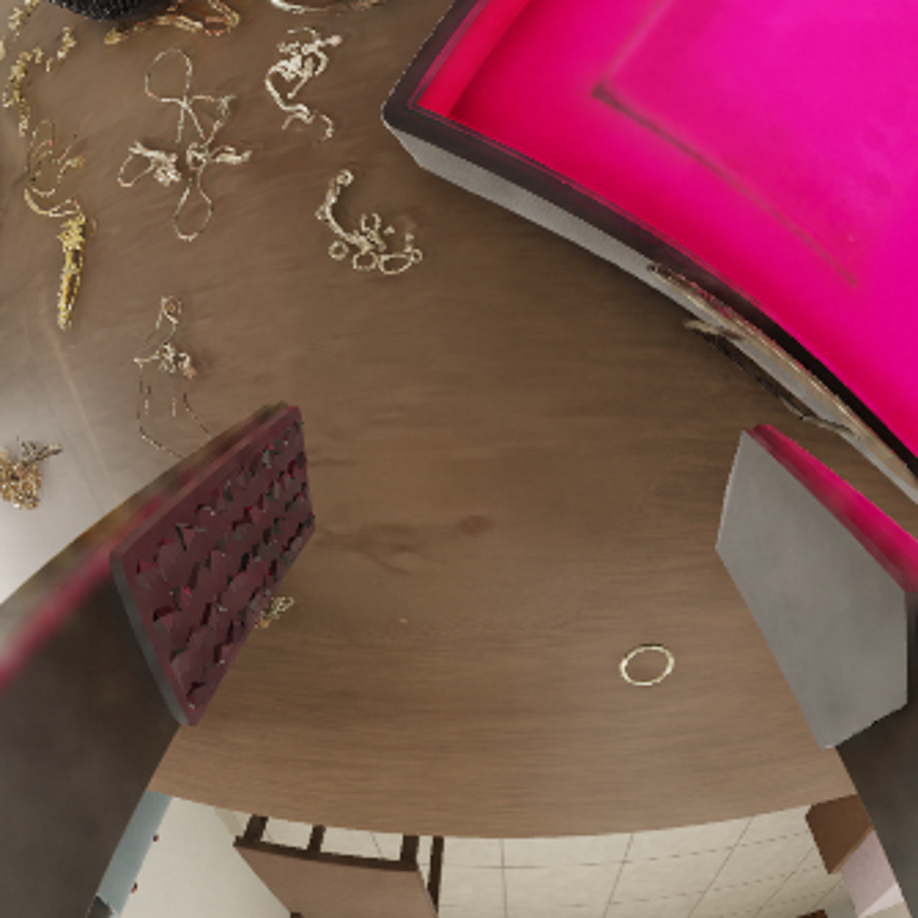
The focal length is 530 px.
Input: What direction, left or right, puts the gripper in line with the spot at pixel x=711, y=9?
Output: Right.
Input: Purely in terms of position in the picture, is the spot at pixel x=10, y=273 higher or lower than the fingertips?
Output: Higher.
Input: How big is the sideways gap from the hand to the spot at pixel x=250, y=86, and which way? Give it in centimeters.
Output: Left 8.9 centimeters.
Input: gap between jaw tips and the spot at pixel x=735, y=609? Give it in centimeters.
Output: 15.6 centimeters.
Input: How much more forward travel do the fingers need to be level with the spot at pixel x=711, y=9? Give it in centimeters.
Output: 6.6 centimeters.
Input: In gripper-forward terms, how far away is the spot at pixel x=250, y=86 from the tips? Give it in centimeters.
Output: 8.6 centimeters.
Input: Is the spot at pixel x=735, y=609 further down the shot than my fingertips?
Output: Yes.
